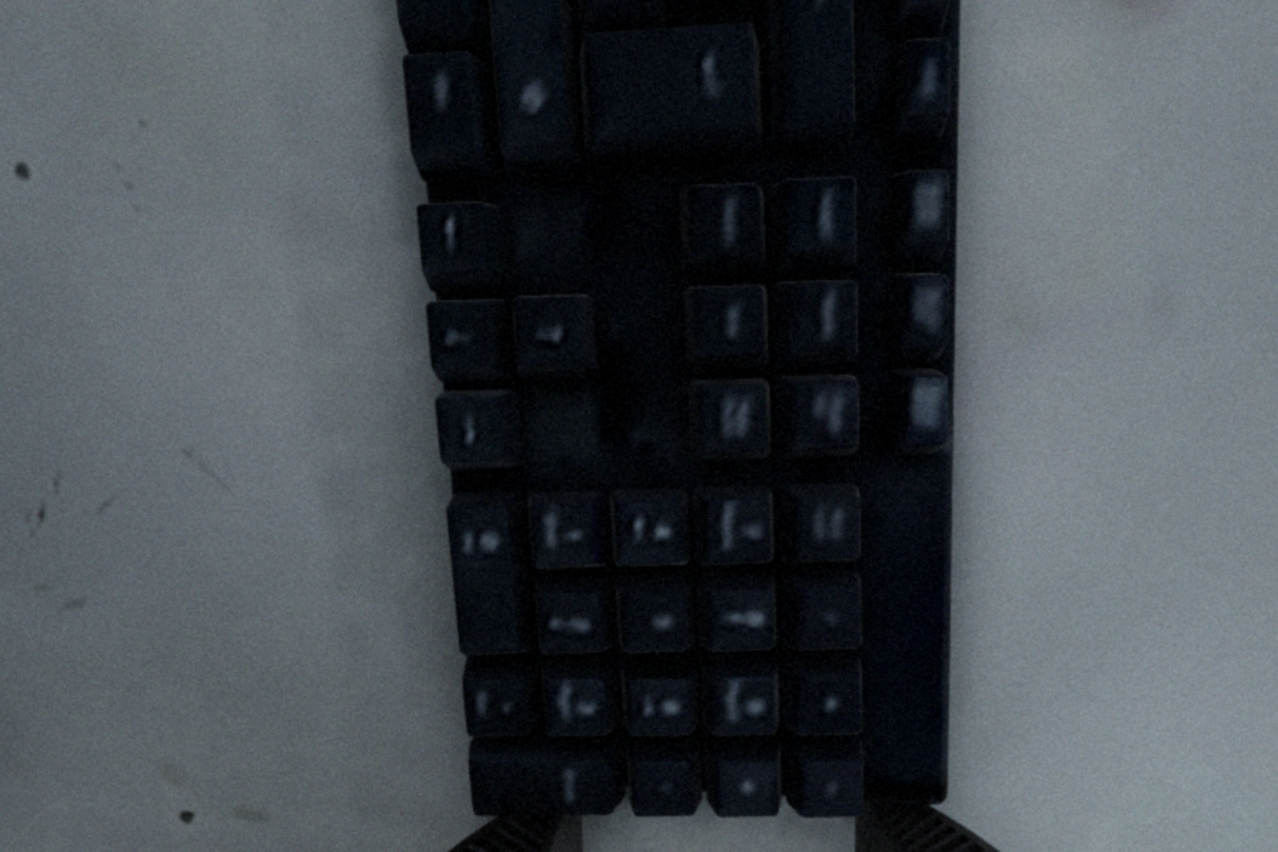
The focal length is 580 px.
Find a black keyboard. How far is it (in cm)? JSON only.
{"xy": [769, 605], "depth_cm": 12.8}
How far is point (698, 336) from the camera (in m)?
0.122
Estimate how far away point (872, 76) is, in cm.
12.1
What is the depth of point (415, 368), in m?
0.149
